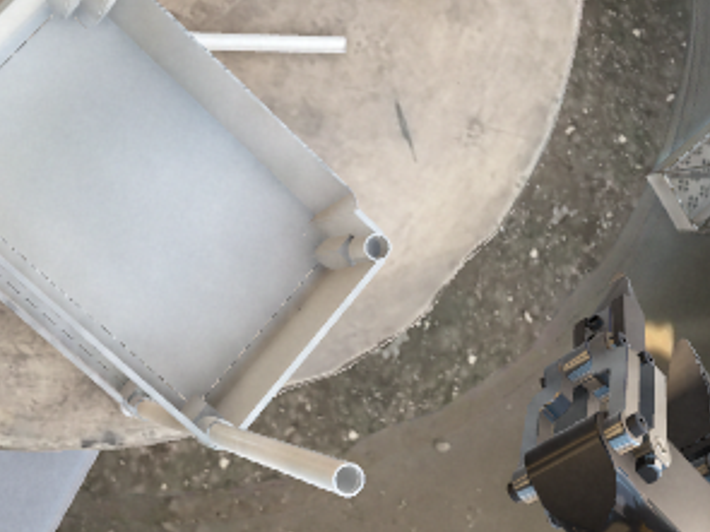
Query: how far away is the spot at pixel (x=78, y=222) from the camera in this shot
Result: About 77.3 cm.
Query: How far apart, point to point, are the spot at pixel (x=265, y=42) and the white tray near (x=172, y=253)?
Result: About 34.2 cm.
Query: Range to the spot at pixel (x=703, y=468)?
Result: About 37.9 cm.
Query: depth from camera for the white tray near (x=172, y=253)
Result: About 79.2 cm.
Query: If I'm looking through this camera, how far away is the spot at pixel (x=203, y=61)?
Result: About 78.0 cm.
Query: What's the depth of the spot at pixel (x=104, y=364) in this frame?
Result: About 102.0 cm.
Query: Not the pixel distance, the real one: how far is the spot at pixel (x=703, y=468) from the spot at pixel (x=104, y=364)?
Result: About 71.6 cm.
